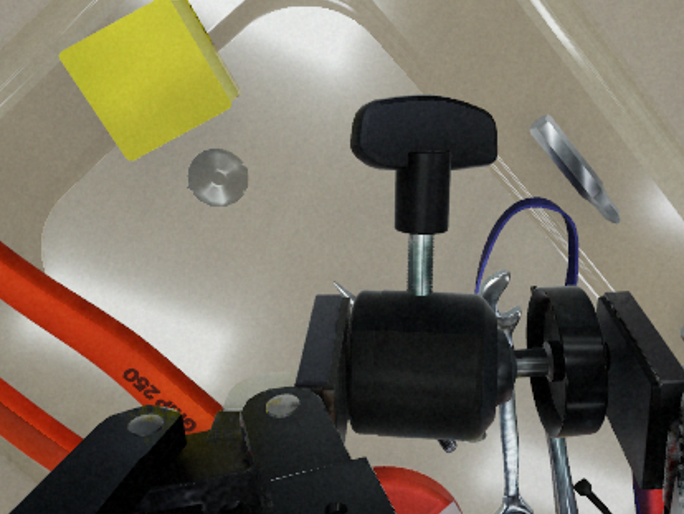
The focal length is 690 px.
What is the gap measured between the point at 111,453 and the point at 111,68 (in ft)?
0.325

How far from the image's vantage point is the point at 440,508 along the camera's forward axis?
22.0 centimetres

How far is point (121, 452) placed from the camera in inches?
3.70

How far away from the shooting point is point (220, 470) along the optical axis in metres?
0.099

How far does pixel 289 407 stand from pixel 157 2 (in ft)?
0.332

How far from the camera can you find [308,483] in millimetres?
81

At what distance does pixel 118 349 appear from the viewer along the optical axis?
7.36 inches

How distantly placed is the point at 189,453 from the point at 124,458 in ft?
0.040

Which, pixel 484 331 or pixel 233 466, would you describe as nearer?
pixel 233 466

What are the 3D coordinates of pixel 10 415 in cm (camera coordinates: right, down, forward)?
(-8.8, 4.2, 19.5)

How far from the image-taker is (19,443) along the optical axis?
198mm

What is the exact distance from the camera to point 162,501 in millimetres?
97

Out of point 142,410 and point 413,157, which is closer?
point 142,410

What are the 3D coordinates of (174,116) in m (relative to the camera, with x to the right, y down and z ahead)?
(-0.039, -0.033, 0.165)

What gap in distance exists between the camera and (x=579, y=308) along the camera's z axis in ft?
0.414

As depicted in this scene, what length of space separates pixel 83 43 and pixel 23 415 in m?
0.102

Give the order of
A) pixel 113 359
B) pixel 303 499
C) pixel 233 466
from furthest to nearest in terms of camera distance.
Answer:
pixel 113 359 > pixel 233 466 > pixel 303 499
